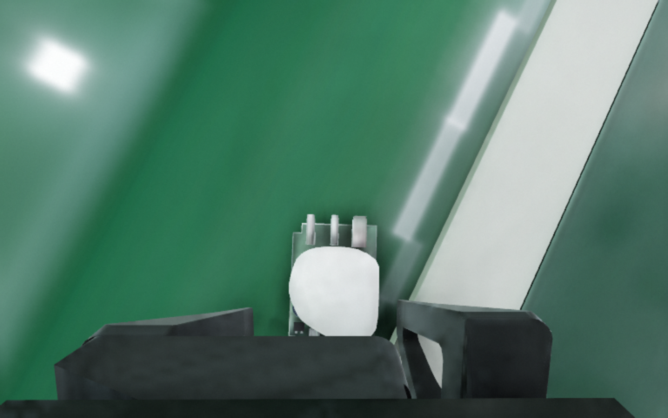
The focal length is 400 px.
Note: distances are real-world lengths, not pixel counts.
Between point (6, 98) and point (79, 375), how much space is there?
172 mm

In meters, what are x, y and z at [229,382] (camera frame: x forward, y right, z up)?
(0.077, -0.020, -0.033)

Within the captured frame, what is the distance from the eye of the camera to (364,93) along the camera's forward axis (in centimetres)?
18.5

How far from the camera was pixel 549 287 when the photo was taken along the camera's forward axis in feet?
0.558

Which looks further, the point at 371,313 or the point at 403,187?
the point at 403,187

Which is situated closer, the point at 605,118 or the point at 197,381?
the point at 197,381

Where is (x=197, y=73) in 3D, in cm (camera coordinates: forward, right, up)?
(18.7, -6.4, 6.3)

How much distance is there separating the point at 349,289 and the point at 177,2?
0.157 m

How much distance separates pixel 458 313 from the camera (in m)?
0.094

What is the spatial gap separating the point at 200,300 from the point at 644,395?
0.630 ft

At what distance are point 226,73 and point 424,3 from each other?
9.9 cm

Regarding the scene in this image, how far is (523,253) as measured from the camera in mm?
171

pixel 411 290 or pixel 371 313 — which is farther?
pixel 411 290

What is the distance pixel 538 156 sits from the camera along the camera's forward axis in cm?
17.5

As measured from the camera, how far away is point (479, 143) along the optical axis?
18.2 cm

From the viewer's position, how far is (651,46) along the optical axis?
18.0cm

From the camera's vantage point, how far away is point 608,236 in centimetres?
17.2
